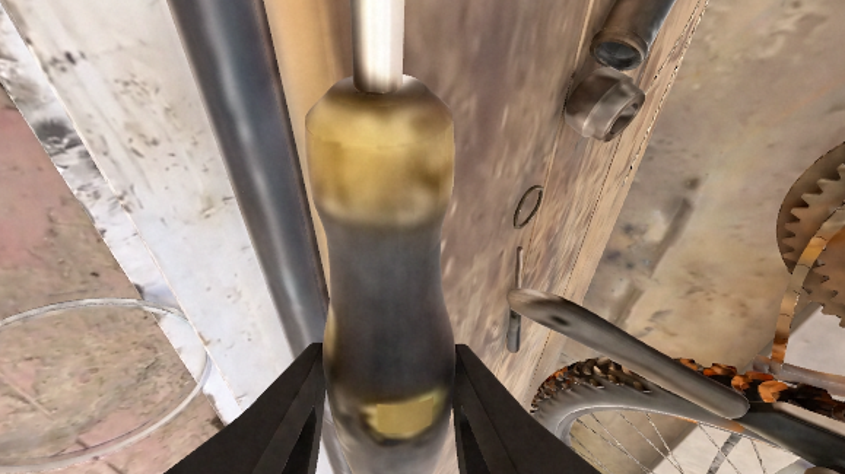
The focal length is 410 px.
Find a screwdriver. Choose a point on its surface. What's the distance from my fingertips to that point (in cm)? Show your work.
Where the fingertips would meet: at (388, 362), depth ≈ 10.5 cm
Screwdriver: at (381, 369), depth ≈ 8.2 cm
Forward = object depth − fingertip depth = 8.2 − 10.5 = -2.3 cm
Right of the fingertips ≈ -0.1 cm
Down from the fingertips ≈ -0.6 cm
Straight-line distance = √(forward² + right² + down²) = √((-2.3)² + (-0.1)² + (-0.6)²) = 2.4 cm
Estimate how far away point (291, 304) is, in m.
0.185
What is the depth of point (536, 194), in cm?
23.1
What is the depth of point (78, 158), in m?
0.745
